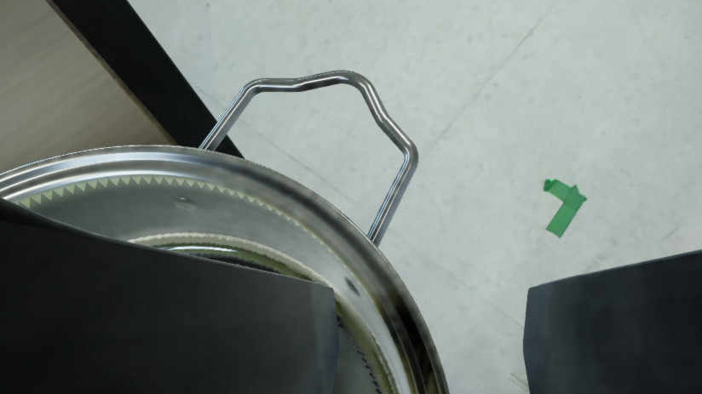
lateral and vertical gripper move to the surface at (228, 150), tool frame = left by 11.2 cm, down by 10.9 cm
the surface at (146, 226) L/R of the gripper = left
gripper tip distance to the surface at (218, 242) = 5.4 cm
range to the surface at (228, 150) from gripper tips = 29.8 cm
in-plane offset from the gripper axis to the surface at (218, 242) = left by 4.1 cm, down by 1.1 cm
